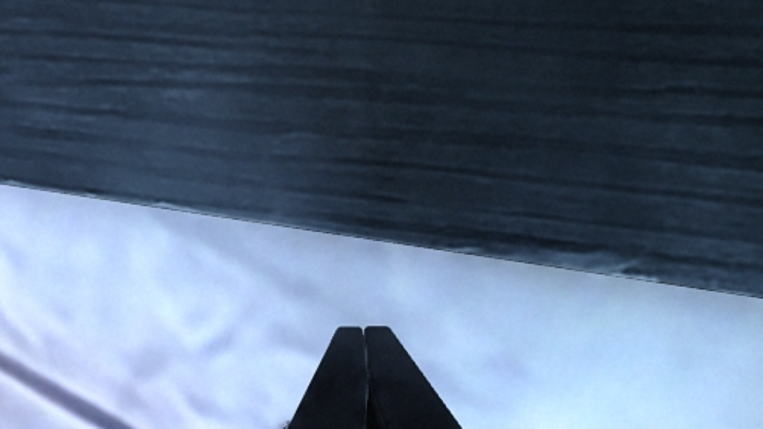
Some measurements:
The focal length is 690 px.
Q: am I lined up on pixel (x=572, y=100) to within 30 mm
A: no
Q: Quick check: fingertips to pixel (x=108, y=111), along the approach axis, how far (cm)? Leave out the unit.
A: 3.7
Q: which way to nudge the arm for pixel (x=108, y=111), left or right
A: left
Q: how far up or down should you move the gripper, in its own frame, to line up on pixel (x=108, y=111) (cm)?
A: up by 2.6
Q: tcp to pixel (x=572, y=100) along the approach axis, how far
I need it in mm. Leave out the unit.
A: 10
